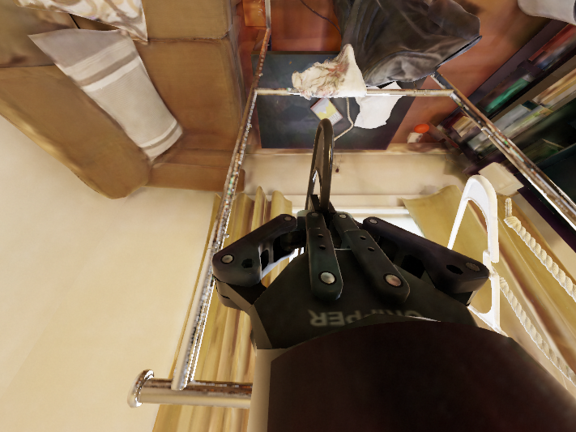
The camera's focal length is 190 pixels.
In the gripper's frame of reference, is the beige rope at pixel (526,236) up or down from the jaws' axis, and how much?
down by 11.1 centimeters

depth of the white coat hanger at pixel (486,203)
around 20.2 centimeters

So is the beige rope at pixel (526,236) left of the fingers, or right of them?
right

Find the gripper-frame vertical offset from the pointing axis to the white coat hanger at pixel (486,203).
down by 1.4 centimeters

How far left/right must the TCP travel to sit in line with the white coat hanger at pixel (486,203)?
right by 19.1 centimeters

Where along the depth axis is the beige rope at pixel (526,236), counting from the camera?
around 31.3 centimeters

